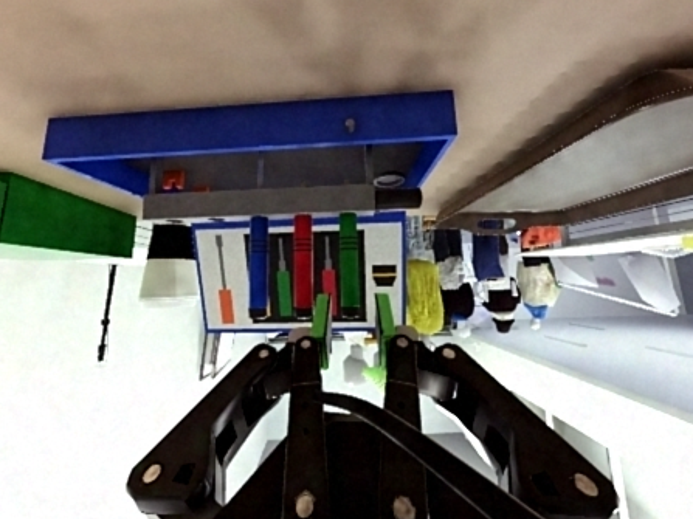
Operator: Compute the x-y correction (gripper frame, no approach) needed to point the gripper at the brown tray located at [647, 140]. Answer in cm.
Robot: right: 28.6, up: 9.4
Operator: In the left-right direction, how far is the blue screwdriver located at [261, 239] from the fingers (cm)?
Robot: left: 6.8
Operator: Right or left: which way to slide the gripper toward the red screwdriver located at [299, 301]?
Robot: left
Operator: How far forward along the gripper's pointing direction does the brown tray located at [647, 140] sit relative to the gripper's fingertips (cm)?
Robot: 15.1
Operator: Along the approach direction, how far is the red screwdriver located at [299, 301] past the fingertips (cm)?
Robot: 1.3
